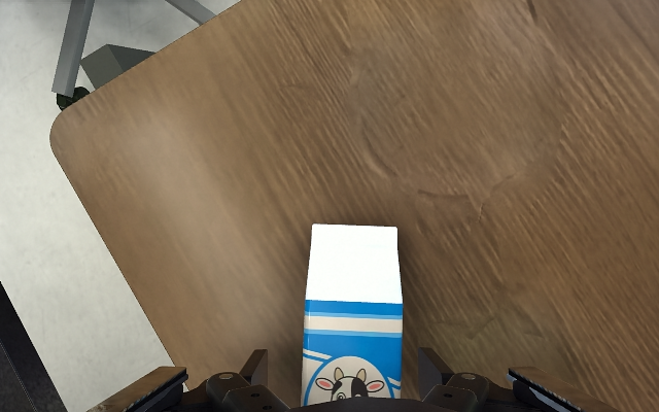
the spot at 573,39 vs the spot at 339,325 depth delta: 0.045 m
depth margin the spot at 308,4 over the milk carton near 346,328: 0.050 m
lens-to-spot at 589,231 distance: 0.193 m
